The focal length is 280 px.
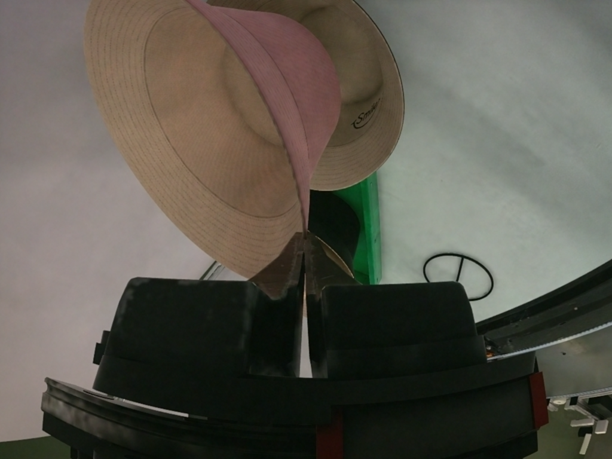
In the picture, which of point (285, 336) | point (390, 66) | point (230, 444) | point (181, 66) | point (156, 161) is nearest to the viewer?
point (230, 444)

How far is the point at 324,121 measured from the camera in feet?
0.572

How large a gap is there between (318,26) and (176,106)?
0.648ft

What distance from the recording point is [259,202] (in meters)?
0.255

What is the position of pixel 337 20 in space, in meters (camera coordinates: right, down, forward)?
(0.037, -0.247, 0.268)

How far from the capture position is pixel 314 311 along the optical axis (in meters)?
0.066

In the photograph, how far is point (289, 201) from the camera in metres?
0.220

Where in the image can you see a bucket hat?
[223, 152]

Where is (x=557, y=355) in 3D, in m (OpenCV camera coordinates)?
(0.598, 0.299, 0.434)

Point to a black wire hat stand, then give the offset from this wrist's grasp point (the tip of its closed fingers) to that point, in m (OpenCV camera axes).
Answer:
(483, 297), offset (0.346, 0.131, 0.320)

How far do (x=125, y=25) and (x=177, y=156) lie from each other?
0.147m

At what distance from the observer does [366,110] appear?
0.311m

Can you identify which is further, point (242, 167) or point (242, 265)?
point (242, 167)

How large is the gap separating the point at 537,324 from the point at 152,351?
65.1 centimetres

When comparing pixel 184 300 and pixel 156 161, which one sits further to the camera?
pixel 156 161

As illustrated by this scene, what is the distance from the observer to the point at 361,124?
303 mm

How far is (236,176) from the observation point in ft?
0.911

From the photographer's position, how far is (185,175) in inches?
10.65
